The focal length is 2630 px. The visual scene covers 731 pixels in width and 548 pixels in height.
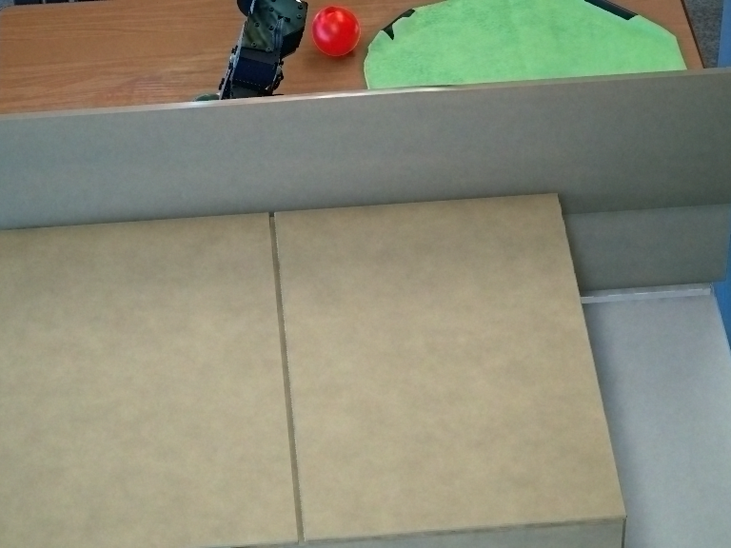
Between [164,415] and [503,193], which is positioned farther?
[503,193]

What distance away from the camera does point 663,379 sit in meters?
2.311

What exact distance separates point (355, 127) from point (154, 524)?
1.310ft

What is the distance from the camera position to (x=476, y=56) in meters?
2.469

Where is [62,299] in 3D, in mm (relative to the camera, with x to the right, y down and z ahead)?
(-254, 21, 2197)

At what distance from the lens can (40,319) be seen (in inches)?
85.81

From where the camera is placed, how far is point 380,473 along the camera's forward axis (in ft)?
6.712

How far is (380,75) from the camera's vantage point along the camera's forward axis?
2.449m

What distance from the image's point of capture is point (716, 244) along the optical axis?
7.729ft

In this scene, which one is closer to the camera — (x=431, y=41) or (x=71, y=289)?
(x=71, y=289)

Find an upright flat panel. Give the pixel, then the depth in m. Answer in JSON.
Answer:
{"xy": [662, 142], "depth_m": 2.250}

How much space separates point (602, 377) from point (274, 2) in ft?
1.445

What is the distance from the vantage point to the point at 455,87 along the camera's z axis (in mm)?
2179

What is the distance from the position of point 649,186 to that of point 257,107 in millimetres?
364

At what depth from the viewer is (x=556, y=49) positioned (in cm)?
247.4

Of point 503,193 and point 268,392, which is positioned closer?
point 268,392

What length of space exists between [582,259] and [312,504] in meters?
0.450

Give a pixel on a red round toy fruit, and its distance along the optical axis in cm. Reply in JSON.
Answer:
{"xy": [340, 32], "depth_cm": 244.5}

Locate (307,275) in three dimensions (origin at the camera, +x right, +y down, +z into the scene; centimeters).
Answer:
(-4.9, 0.1, 221.5)
